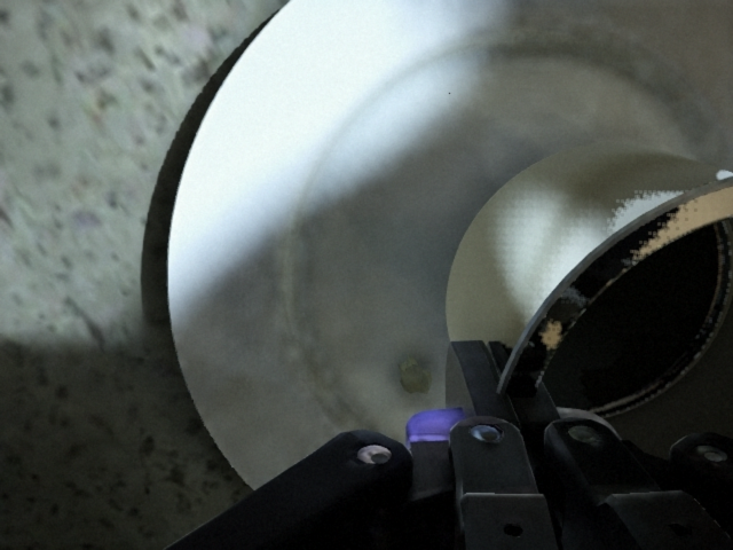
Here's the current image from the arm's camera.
[INFO] camera depth of the surface at (603, 157): 19 cm
[INFO] direct distance the surface at (183, 246)–the surface at (321, 536): 13 cm
[INFO] the surface at (585, 118) / the surface at (603, 157) distance: 6 cm
[INFO] measured depth of the surface at (585, 118): 24 cm
[INFO] the surface at (321, 536) distance from viewpoint: 10 cm
[INFO] the surface at (482, 228) depth: 20 cm
[INFO] the surface at (183, 246) distance from viewpoint: 22 cm
[INFO] lens-to-surface at (76, 50) distance: 22 cm
